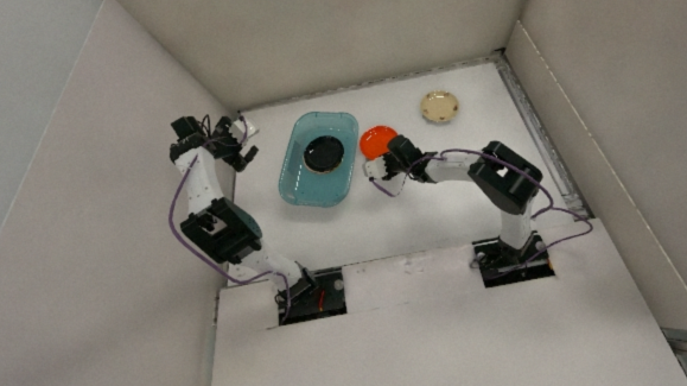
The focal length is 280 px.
Question: With the gripper opened to 10 centimeters, will the beige plate at (430, 106) fit between the fingers?
[A] Yes [B] No
Answer: [B] No

Question: The black plate at (330, 152) width?
[A] 23.7 centimeters [B] 15.0 centimeters
Answer: [B] 15.0 centimeters

Question: How distant is the teal plastic bin at (304, 131) from the black plate at (330, 152)?
[A] 5.0 centimeters [B] 8.6 centimeters [C] 2.9 centimeters [D] 14.6 centimeters
Answer: [D] 14.6 centimeters

